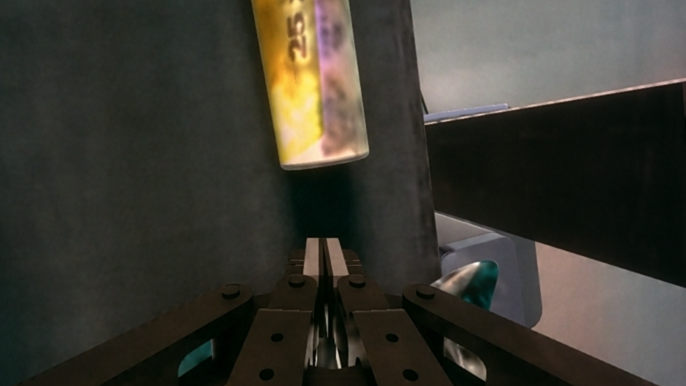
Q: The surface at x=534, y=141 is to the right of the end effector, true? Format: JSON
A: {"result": true}
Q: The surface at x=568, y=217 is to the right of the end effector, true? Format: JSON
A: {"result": true}
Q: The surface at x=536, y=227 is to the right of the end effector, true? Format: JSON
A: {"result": true}
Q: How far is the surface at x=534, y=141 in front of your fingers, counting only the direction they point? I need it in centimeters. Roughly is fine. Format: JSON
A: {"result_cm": 18}
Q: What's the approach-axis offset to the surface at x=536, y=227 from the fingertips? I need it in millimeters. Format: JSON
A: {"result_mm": 182}
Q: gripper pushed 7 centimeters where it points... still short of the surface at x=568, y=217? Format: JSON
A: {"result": true}
